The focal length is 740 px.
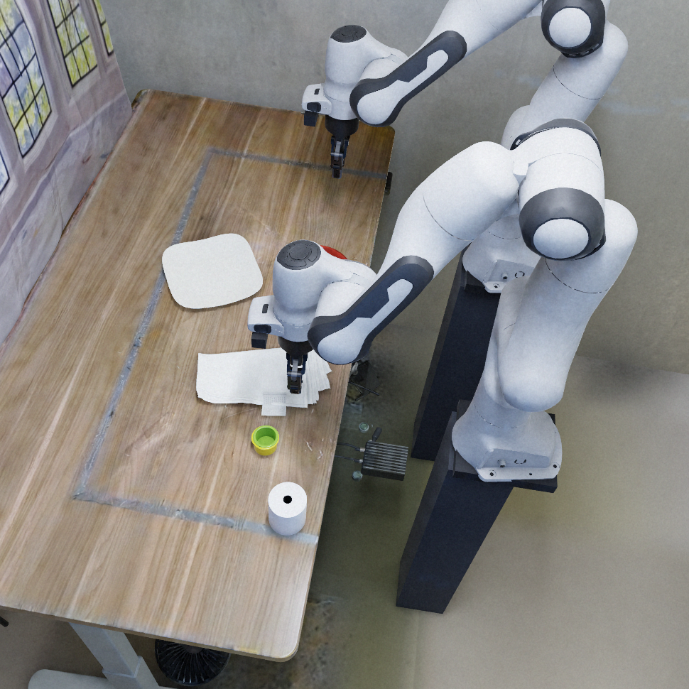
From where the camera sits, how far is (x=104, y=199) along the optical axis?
188.3 centimetres

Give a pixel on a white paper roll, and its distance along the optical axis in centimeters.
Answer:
(288,512), 132.2 centimeters

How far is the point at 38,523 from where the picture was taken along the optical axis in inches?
53.69

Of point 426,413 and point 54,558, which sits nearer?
point 54,558

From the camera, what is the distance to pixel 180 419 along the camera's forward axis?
4.969 ft

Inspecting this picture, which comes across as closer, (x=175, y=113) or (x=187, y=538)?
(x=187, y=538)

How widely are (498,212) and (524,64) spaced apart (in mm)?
1123

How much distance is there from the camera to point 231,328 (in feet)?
5.46

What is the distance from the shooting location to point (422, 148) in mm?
2189

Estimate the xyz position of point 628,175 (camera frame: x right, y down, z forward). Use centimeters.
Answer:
(82.4, -49.0, 214.3)

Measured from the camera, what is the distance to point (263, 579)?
132.8cm

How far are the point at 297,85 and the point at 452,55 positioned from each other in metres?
0.84

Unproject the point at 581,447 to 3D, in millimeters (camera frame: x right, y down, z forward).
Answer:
(817, 357, 2548)

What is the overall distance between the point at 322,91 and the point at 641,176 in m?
1.07

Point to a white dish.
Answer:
[234, 266]

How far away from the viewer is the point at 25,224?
1.57 m

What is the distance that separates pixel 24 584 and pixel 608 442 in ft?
6.40

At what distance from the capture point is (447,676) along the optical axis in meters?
2.07

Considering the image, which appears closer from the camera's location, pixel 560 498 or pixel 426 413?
pixel 426 413
